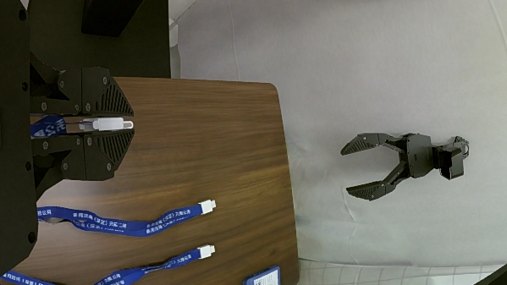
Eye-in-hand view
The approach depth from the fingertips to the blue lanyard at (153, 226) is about 27.4cm.
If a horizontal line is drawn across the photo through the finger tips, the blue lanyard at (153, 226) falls below it.
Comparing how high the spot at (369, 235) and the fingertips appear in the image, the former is lower.
